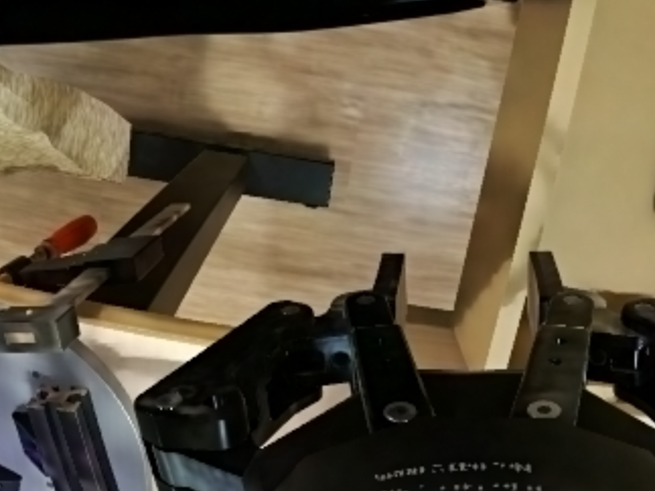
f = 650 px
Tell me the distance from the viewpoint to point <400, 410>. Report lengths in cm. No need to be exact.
I'd say 11cm.

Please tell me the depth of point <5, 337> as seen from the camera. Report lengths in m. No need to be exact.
Somewhere near 0.30m.

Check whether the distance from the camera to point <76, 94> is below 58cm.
yes

